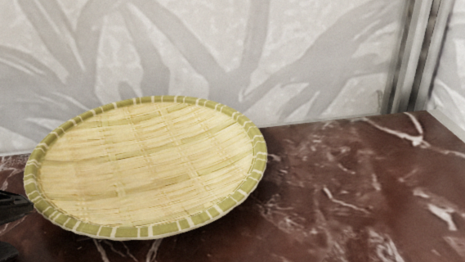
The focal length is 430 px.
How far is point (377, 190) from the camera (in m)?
0.301
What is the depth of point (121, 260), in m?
0.262
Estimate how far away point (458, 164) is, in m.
0.320
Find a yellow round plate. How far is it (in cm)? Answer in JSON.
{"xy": [104, 187], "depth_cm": 30.9}
